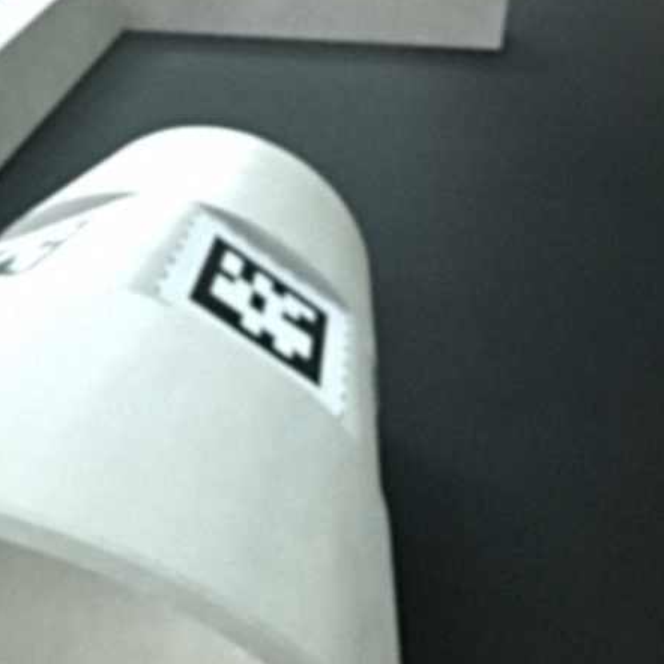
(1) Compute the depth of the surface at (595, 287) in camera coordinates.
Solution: 20.2 cm
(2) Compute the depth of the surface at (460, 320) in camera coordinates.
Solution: 19.4 cm
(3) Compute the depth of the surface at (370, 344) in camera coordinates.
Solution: 12.3 cm
